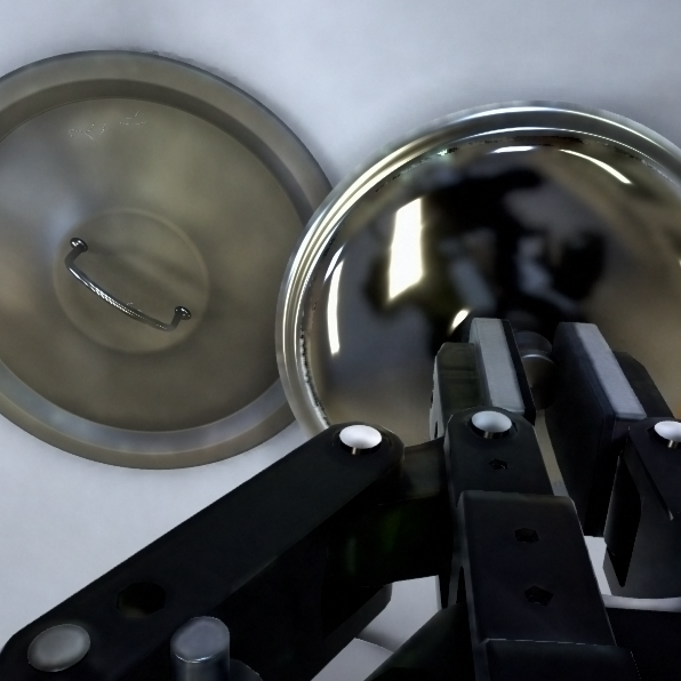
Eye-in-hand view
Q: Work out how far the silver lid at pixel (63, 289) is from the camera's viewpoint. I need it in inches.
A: Maybe 7.9 inches.
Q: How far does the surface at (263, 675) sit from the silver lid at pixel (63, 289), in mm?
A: roughly 121 millimetres
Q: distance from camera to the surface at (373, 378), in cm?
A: The surface at (373, 378) sits about 17.1 centimetres away.
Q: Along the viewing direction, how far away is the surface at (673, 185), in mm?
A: Approximately 159 millimetres.
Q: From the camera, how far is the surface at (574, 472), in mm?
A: The camera is 145 millimetres from the surface at (574, 472).
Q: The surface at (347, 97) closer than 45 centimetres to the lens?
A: yes
